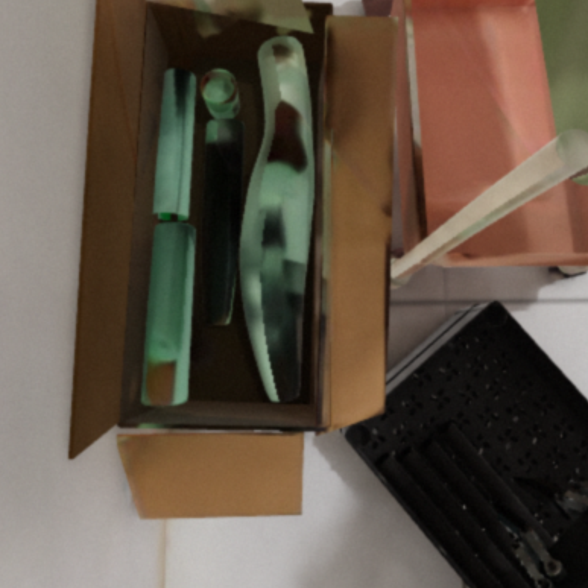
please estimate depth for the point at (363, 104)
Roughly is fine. ~37cm
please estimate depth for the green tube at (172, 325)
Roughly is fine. ~37cm
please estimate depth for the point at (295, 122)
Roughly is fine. ~38cm
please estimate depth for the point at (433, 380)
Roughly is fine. ~45cm
